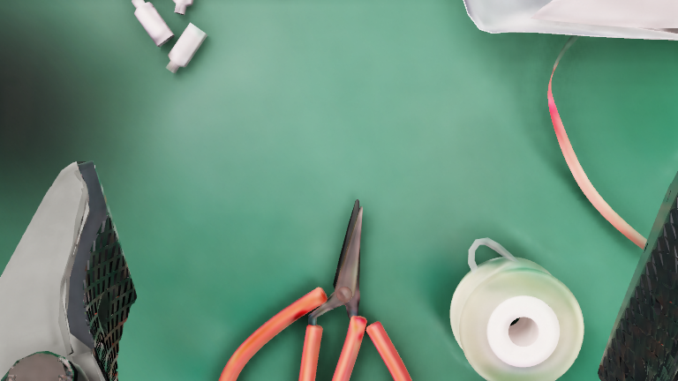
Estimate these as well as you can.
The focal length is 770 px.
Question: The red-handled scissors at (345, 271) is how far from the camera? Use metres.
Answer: Maybe 0.311 m.

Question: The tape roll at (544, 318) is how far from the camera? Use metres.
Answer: Maybe 0.284 m.

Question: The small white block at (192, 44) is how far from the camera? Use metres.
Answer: Maybe 0.308 m.

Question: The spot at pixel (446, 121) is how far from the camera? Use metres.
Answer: Maybe 0.313 m.

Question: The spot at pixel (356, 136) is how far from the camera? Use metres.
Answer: Maybe 0.314 m.

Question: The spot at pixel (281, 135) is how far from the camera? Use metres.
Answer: Maybe 0.315 m.

